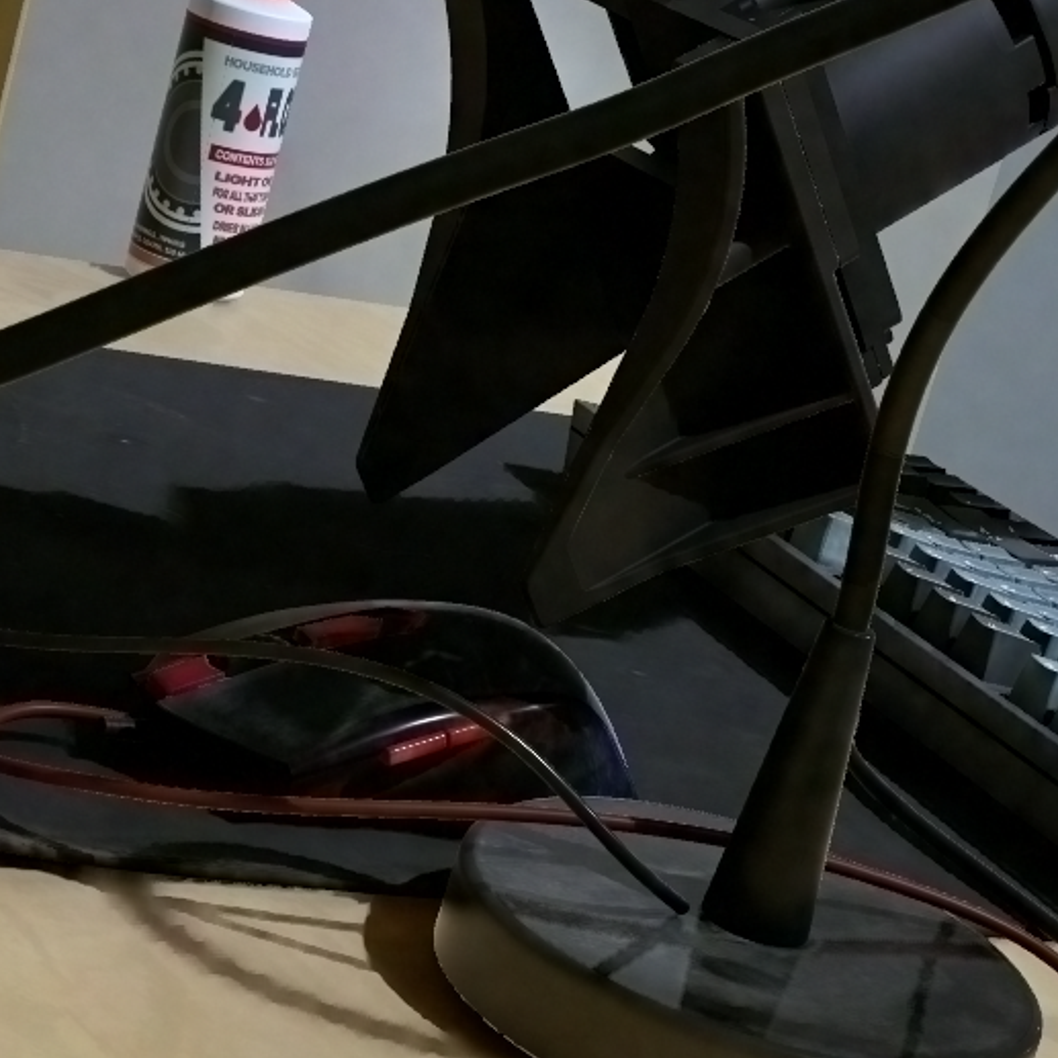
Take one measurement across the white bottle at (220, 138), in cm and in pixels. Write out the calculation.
Actual size ≈ 4.0 cm
Edge pixels: (160, 124), (278, 153)
Size in the image = √((278 - 160)² + (153 - 124)²) = 122 px
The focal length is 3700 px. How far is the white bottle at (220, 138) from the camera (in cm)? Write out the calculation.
Distance = focal length · actual size / size in the image = 3700 · 4.0 / 122 = 121.3 cm
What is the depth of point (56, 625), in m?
0.850
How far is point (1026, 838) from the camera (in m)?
0.894
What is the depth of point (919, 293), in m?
1.863
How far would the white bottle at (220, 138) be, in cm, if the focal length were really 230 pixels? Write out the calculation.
Distance = focal length · actual size / size in the image = 230 · 4.0 / 122 = 7.5 cm
